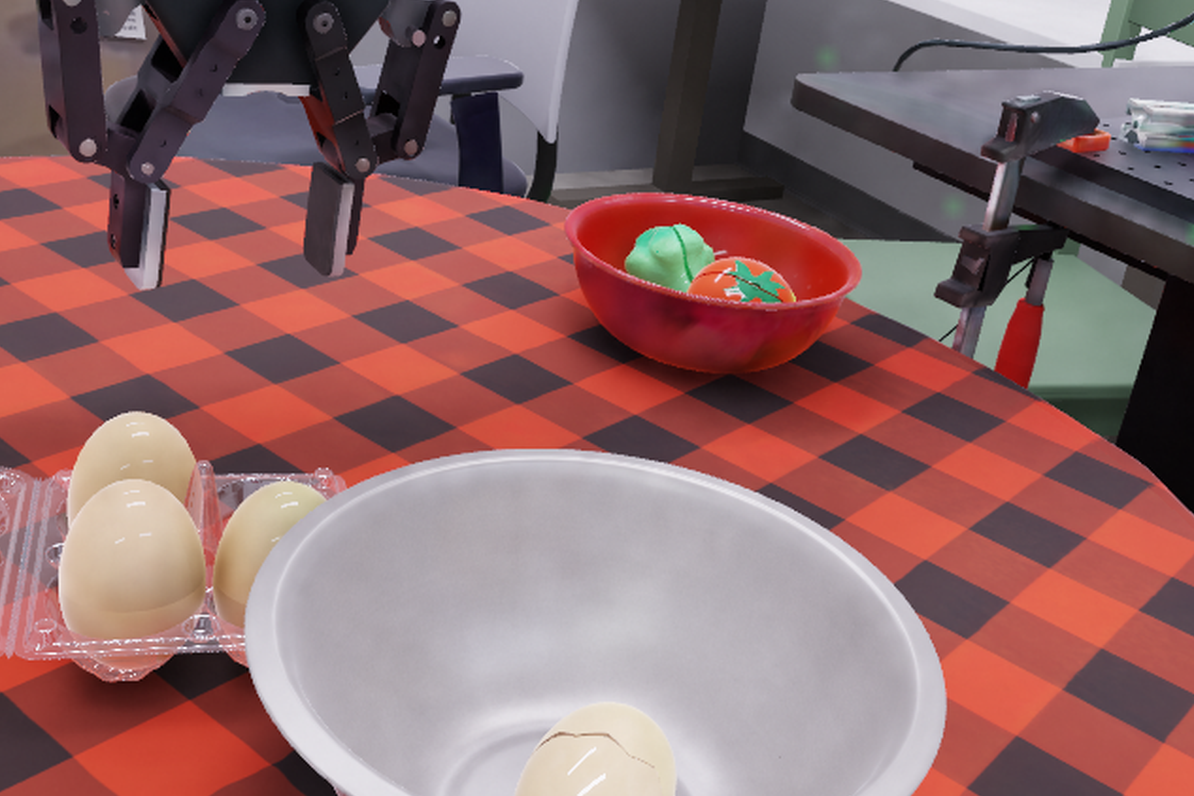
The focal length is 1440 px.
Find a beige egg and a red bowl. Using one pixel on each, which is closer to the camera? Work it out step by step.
Beige egg: at (132, 578), depth ≈ 43.9 cm
Red bowl: at (806, 261), depth ≈ 82.2 cm
Compare the depths: 43.9 < 82.2
Closer to the camera: beige egg
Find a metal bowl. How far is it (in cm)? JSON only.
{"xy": [823, 676], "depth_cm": 45.4}
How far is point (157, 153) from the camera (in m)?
0.456
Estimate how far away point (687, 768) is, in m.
0.466
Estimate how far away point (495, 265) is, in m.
0.847
